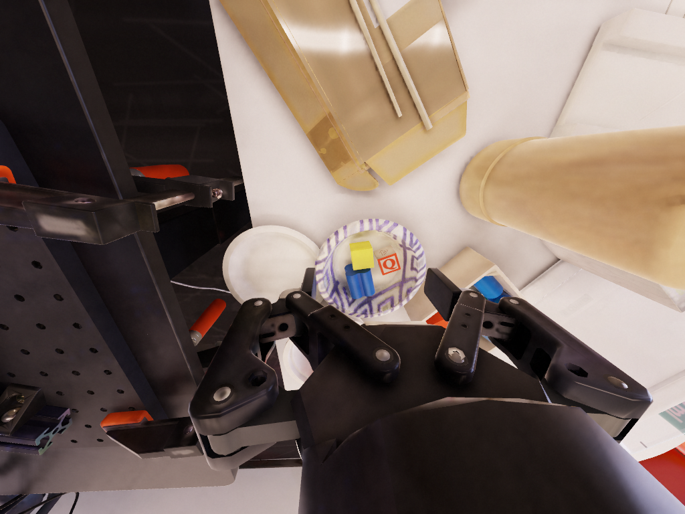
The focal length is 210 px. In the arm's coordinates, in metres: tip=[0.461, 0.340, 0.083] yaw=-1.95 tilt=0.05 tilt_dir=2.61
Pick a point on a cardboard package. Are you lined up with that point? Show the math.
Cardboard package: at (314, 51)
Spot straight below the gripper: (356, 233)
Gap right in the picture ≈ -0.045 m
Gap up in the picture ≈ 0.165 m
Picture right, in the arm's axes = (cos(yaw), sin(yaw)) = (cos(-1.95), sin(-1.95)) = (-0.370, -0.929)
Picture up, in the arm's axes = (-sin(yaw), cos(yaw)) = (0.929, -0.370)
Move = gap right × picture right + gap up × picture up = -0.045 × (-0.370, -0.929) + 0.165 × (0.929, -0.370) = (0.170, -0.019) m
Target = tip + move = (0.461, 0.340) + (0.170, -0.019) = (0.631, 0.321) m
Length of the move = √(0.170² + (-0.019)²) = 0.171 m
Lined up (within 0.02 m)? 0.171 ≥ 0.02, so no
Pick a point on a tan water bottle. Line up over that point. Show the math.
Tan water bottle: at (552, 189)
Spot straight below the gripper: (356, 233)
Gap right in the picture ≈ 0.138 m
Gap up in the picture ≈ 0.066 m
Picture right, in the arm's axes = (cos(yaw), sin(yaw)) = (cos(-1.95), sin(-1.95)) = (-0.370, -0.929)
Picture up, in the arm's axes = (-sin(yaw), cos(yaw)) = (0.929, -0.370)
Move = gap right × picture right + gap up × picture up = 0.138 × (-0.370, -0.929) + 0.066 × (0.929, -0.370) = (0.010, -0.153) m
Target = tip + move = (0.461, 0.340) + (0.010, -0.153) = (0.471, 0.187) m
Length of the move = √(0.010² + (-0.153)²) = 0.153 m
Lined up before moving (within 0.02 m)? 0.153 ≥ 0.02, so no
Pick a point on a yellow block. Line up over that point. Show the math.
Yellow block: at (363, 255)
Spot straight below the gripper: (356, 233)
Gap right in the picture ≈ 0.013 m
Gap up in the picture ≈ -0.033 m
Picture right, in the arm's axes = (cos(yaw), sin(yaw)) = (cos(-1.95), sin(-1.95)) = (-0.370, -0.929)
Picture up, in the arm's axes = (-sin(yaw), cos(yaw)) = (0.929, -0.370)
Move = gap right × picture right + gap up × picture up = 0.013 × (-0.370, -0.929) + (-0.033) × (0.929, -0.370) = (-0.035, 0.000) m
Target = tip + move = (0.461, 0.340) + (-0.035, 0.000) = (0.426, 0.340) m
Length of the move = √((-0.035)² + 0.000²) = 0.035 m
Lined up before moving (within 0.02 m)? 0.035 ≥ 0.02, so no
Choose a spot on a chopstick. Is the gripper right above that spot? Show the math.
Chopstick: at (417, 100)
Spot straight below the gripper: (356, 233)
Gap right in the picture ≈ 0.049 m
Gap up in the picture ≈ 0.133 m
Picture right, in the arm's axes = (cos(yaw), sin(yaw)) = (cos(-1.95), sin(-1.95)) = (-0.370, -0.929)
Picture up, in the arm's axes = (-sin(yaw), cos(yaw)) = (0.929, -0.370)
Move = gap right × picture right + gap up × picture up = 0.049 × (-0.370, -0.929) + 0.133 × (0.929, -0.370) = (0.105, -0.095) m
Target = tip + move = (0.461, 0.340) + (0.105, -0.095) = (0.566, 0.245) m
Length of the move = √(0.105² + (-0.095)²) = 0.142 m
Lined up (within 0.02 m)? 0.142 ≥ 0.02, so no
